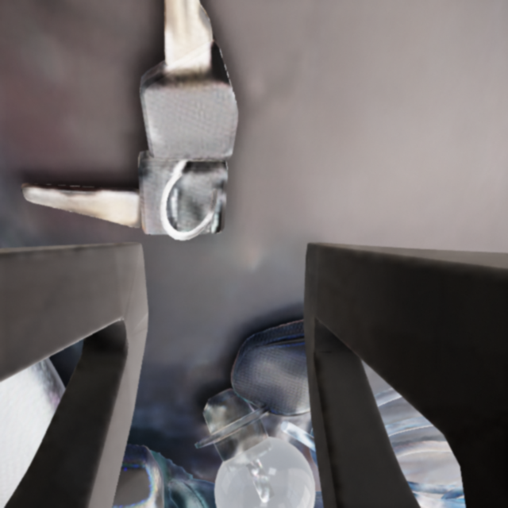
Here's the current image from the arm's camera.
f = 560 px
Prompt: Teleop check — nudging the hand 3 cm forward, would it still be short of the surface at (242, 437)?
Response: yes

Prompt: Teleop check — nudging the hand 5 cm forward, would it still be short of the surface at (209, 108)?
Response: no

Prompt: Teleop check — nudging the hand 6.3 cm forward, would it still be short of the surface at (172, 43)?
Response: no

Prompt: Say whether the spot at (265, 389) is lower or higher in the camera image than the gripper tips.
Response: lower

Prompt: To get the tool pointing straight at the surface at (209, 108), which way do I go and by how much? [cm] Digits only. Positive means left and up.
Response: [0.4, 2.2]

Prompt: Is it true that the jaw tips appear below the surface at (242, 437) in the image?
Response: no

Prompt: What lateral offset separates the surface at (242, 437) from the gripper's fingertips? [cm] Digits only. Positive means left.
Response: -0.1

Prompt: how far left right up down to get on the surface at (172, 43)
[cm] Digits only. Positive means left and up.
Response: [1.1, 3.4]

